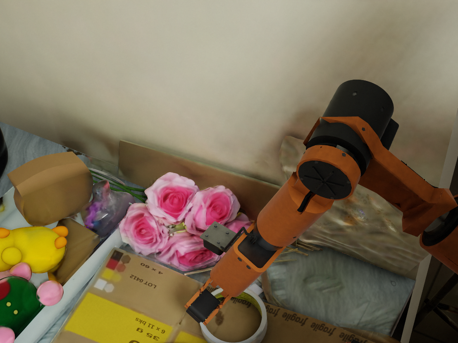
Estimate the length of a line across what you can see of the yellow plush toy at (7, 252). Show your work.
Real size ≈ 5.9 cm
Edge pixels: (7, 229), (8, 269)
Size in the image = sqrt((8 - 7)^2 + (269 - 229)^2) = 40 px
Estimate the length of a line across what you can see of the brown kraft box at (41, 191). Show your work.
Real size ≈ 12.3 cm
Edge pixels: (14, 202), (90, 172)
Size in the image = sqrt((90 - 14)^2 + (202 - 172)^2) = 82 px
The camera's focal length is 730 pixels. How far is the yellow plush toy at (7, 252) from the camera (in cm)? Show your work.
Distance = focal length * real size / size in the image = 730 * 5.9 / 40 = 107.7 cm
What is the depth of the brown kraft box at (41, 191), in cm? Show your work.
Distance = focal length * real size / size in the image = 730 * 12.3 / 82 = 109.5 cm
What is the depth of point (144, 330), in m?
1.04
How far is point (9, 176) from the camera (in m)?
1.12
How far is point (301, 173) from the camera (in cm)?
61.3
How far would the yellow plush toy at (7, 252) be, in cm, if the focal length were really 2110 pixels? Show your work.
Distance = focal length * real size / size in the image = 2110 * 5.9 / 40 = 311.2 cm
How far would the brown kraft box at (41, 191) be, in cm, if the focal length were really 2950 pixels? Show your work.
Distance = focal length * real size / size in the image = 2950 * 12.3 / 82 = 442.5 cm
